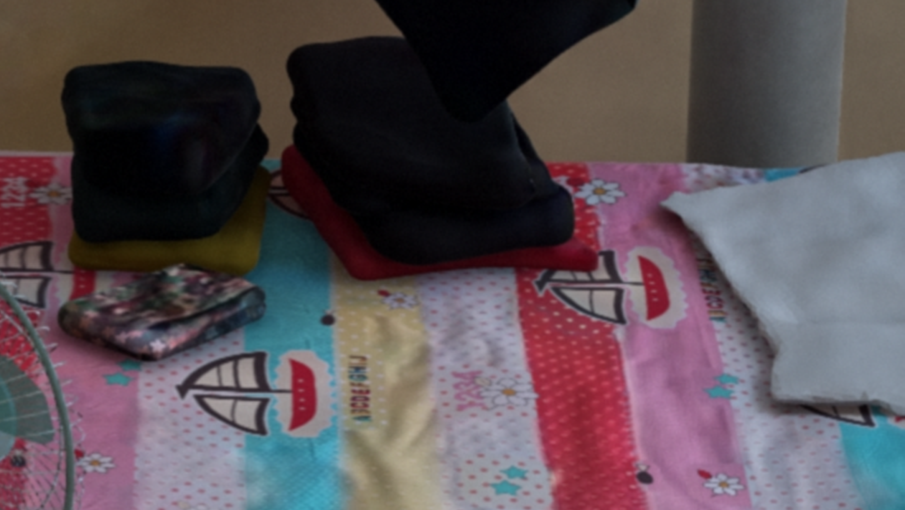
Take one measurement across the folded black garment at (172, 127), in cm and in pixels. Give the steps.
Real size ≈ 20.0 cm
Edge pixels: (66, 121), (252, 133)
Apparent size = √((252 − 66)² + (133 − 121)²) = 186 px
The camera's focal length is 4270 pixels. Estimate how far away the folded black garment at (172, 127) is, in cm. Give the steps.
Distance from the camera = focal length × real size ÷ apparent size = 4270 × 20.0 ÷ 186 = 459.1 cm
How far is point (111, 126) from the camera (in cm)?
441.2
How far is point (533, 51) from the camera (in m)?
4.313
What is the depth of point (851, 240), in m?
4.553
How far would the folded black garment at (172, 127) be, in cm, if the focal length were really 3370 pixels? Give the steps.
Distance from the camera = focal length × real size ÷ apparent size = 3370 × 20.0 ÷ 186 = 362.4 cm
